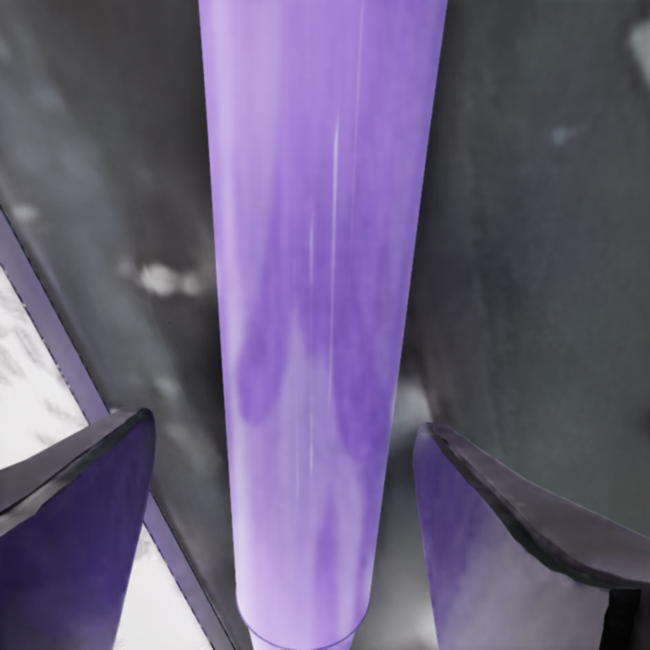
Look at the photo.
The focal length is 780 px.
> What is the Euclidean distance between the purple stick at x=314, y=216 and point x=622, y=509? No need to be exact.
Roughly 0.12 meters.
> From the camera, how far is point x=116, y=612? No need to be exact.
Roughly 0.13 meters.
> Okay, how far behind the purple stick at x=314, y=216 does point x=626, y=380 sit? No need to be exact.
Roughly 0.06 meters.
> Is point x=622, y=509 nearer than 0.08 meters to the camera or not?
No.
> In this picture, how far from the camera is point x=9, y=112? No need to be exact.
Roughly 0.14 meters.
> What distance separates point x=134, y=362 from the camera? No need to be exact.
Roughly 0.16 meters.
